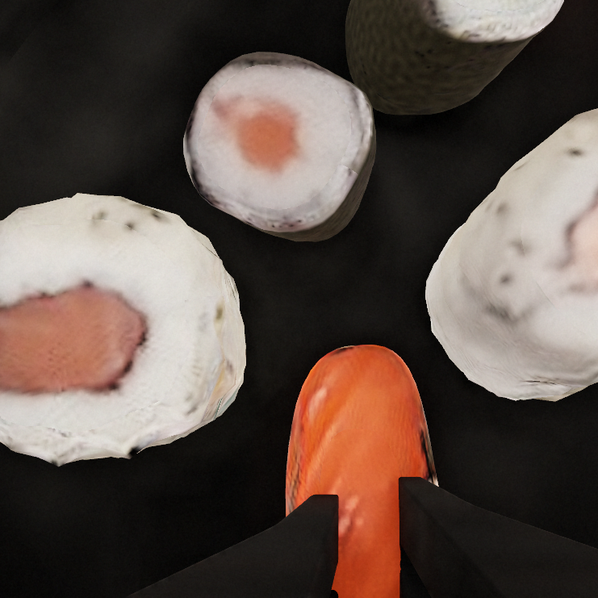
From the hand's current position, the salmon maki @ [306, 147] is to the left.
In the gripper's forward direction, the gap from the tips to the salmon maki @ [306, 147] measures 7 millimeters.
For the fingers to point right at the salmon maki @ [306, 147], the wrist-cam view says move up.
